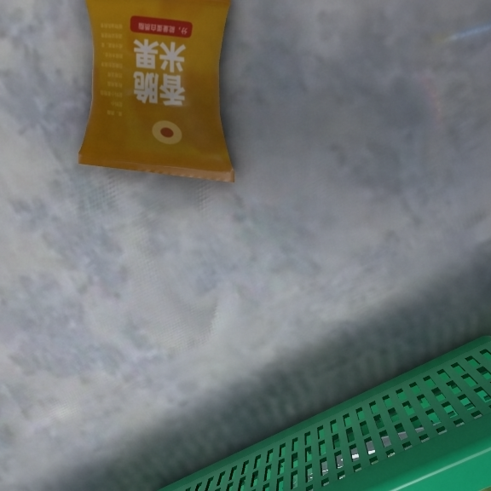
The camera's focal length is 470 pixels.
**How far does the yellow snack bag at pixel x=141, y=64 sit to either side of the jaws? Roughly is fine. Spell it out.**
Four centimetres left.

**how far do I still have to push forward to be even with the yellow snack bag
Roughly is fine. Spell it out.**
Thirteen centimetres.

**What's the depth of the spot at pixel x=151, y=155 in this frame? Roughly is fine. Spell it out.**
Twenty-one centimetres.

